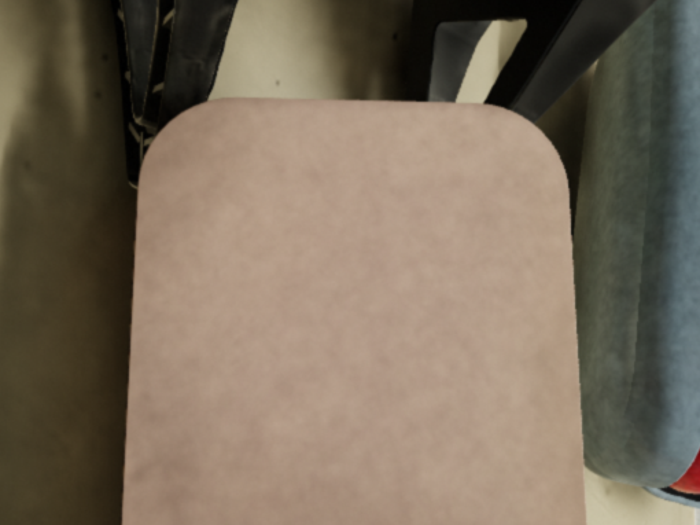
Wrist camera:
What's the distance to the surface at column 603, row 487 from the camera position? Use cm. approximately 20.3 cm
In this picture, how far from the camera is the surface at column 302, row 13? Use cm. approximately 15.5 cm
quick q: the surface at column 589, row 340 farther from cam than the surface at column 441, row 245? yes
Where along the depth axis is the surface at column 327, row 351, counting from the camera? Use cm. approximately 9.1 cm
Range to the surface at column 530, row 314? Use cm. approximately 9.3 cm
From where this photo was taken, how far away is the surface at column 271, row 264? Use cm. approximately 9.3 cm
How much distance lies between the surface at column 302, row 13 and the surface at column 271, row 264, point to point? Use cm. approximately 8.8 cm
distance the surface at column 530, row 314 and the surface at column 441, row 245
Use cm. approximately 1.7 cm
